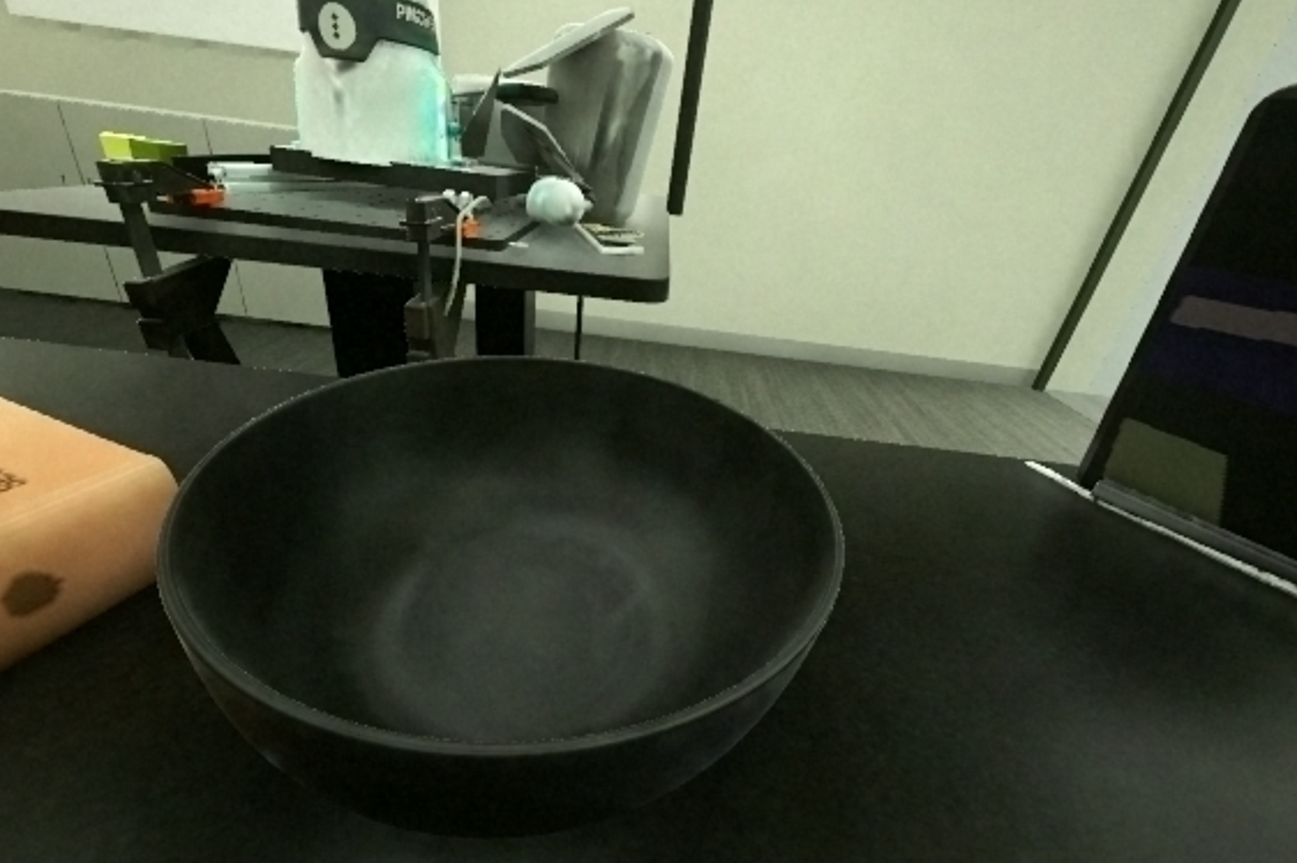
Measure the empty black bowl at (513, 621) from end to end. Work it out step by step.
Actual span: about 14.2 cm
Edge pixels: (161, 597), (834, 597)
Span in pixels = 834 - 161 = 673 px
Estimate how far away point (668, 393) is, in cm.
22.2
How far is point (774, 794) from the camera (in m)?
0.144
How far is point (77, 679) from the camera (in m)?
0.150
